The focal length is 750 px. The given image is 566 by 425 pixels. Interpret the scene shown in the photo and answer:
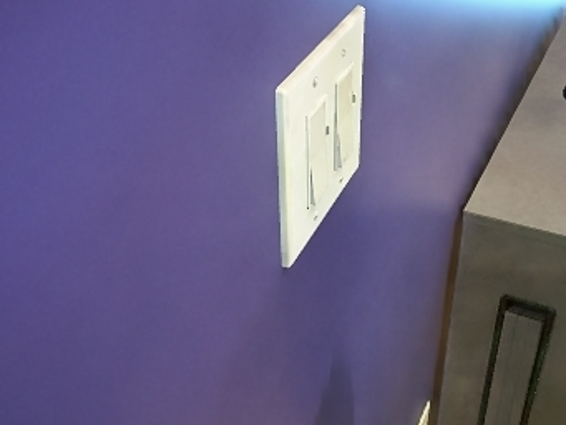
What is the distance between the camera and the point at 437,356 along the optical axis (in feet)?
4.214

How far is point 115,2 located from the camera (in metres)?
0.260

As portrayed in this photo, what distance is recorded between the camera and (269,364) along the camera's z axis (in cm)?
50.1

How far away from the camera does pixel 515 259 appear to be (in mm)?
1083

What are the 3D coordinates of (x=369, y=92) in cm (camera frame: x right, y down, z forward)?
(6.4, -9.0, 56.3)

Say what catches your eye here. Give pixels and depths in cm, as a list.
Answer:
- light switch (316,191): 47.5 cm

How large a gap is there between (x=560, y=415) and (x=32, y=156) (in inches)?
45.66

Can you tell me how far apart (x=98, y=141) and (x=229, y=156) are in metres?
0.110

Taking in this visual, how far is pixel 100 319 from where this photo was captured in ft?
0.977

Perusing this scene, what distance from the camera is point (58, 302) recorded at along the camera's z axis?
0.885 feet

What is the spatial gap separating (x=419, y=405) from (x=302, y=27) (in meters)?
0.931

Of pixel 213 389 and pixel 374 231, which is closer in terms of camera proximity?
pixel 213 389

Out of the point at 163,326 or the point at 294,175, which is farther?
the point at 294,175

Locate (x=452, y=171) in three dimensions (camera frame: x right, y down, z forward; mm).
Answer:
(218, -52, 981)

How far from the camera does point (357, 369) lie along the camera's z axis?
749 millimetres

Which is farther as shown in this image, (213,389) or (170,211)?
(213,389)

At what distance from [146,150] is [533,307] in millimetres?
931

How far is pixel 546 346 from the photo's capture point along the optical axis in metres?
1.145
